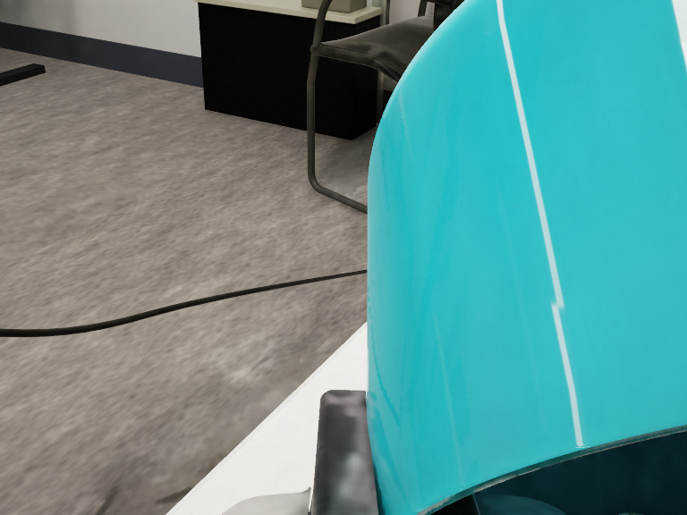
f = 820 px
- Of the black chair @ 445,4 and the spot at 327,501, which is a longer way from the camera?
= black chair @ 445,4
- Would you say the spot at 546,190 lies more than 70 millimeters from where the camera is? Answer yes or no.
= Yes
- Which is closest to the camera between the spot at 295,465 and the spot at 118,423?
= spot at 295,465
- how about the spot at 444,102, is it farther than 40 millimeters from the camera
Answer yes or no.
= Yes
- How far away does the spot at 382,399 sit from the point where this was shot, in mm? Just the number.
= 105
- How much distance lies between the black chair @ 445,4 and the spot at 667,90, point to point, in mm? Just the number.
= 2004
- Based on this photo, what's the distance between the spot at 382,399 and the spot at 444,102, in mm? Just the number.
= 40
